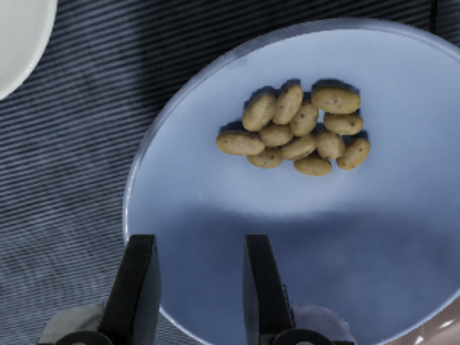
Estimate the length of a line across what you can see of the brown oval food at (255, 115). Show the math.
Real size ≈ 2.0 cm
Edges: (244, 127), (275, 96)
Size in pixels = √((275 - 244)² + (127 - 96)²) = 44 px
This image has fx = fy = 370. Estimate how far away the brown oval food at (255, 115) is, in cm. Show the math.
Distance from the camera = focal length × real size / size in pixels = 370 × 2.0 / 44 = 16.8 cm
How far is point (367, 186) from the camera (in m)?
0.204
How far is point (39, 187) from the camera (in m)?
0.215
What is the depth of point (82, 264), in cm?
24.4
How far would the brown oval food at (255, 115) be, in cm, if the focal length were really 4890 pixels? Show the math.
Distance from the camera = focal length × real size / size in pixels = 4890 × 2.0 / 44 = 222.3 cm
